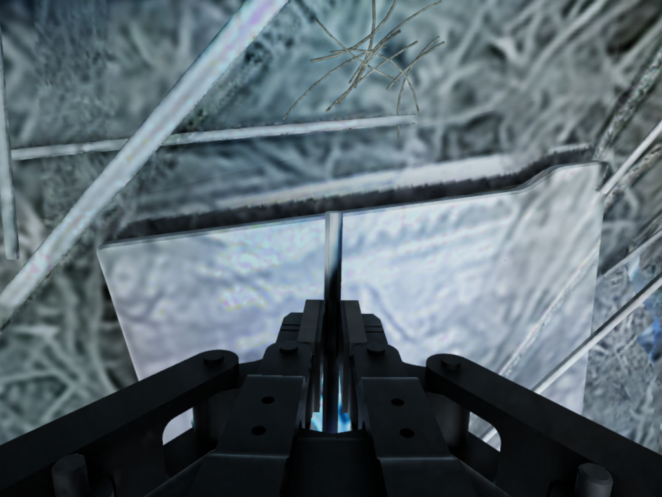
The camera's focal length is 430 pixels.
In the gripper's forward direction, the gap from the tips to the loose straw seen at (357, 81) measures 11.2cm.
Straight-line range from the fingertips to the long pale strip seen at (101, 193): 11.1cm.
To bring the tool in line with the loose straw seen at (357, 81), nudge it right.
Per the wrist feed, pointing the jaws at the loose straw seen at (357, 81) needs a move up.
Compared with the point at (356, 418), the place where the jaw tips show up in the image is higher.
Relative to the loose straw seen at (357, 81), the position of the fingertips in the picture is lower.
